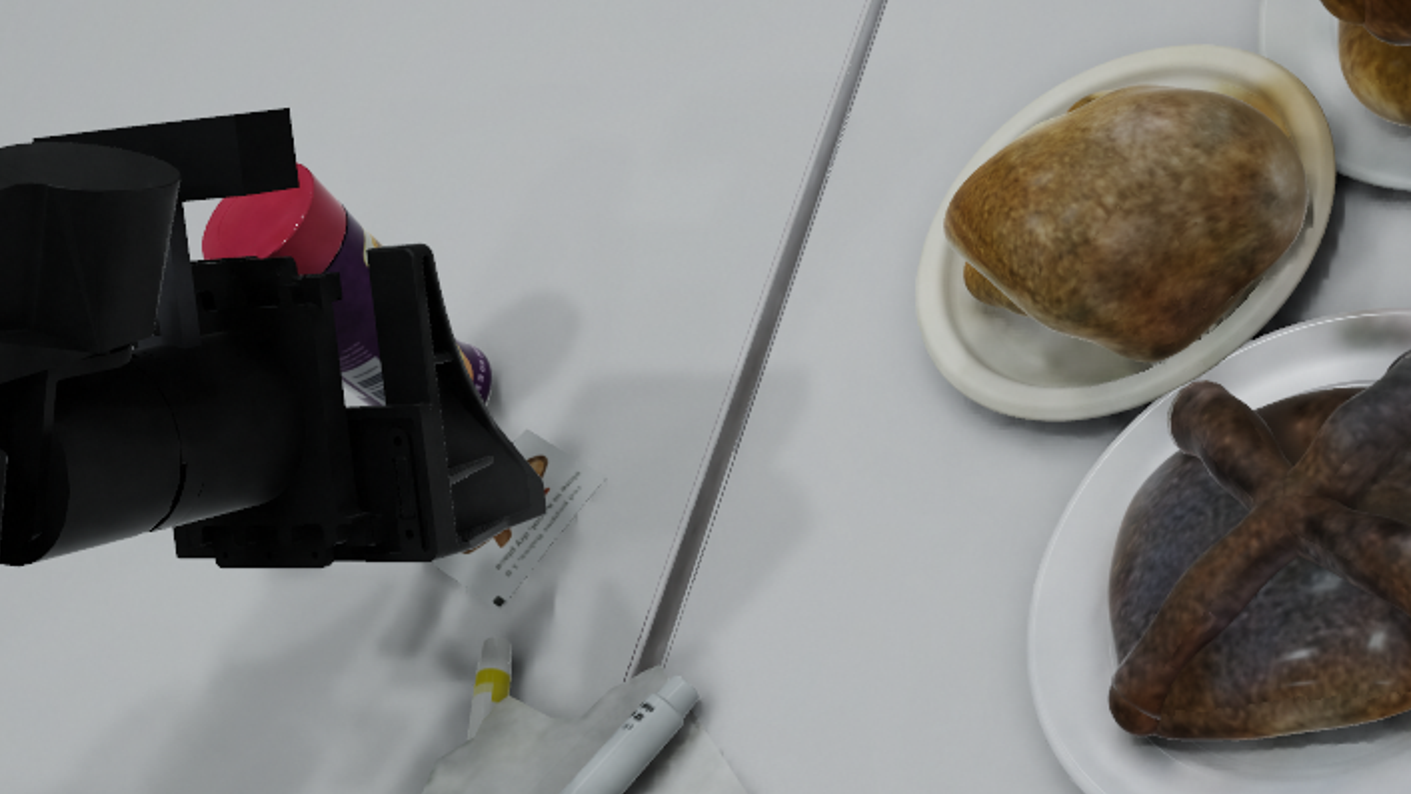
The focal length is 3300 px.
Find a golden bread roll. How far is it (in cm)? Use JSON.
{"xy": [1178, 183], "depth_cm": 101.2}
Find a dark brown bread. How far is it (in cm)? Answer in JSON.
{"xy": [1272, 597], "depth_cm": 93.3}
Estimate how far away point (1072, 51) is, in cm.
116.7
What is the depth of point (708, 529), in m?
1.123
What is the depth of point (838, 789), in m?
1.023
